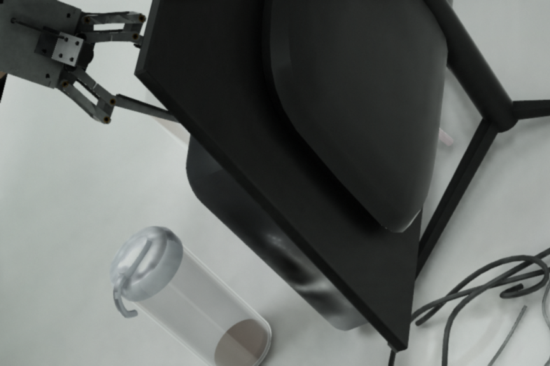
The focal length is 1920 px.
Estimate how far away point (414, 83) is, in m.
1.603
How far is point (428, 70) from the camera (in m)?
1.635
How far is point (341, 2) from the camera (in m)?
1.530
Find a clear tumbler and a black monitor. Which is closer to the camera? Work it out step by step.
Clear tumbler: at (203, 296), depth: about 176.5 cm
Black monitor: at (260, 79), depth: about 146.3 cm
Depths: 146.3 < 176.5
Closer to the camera: black monitor
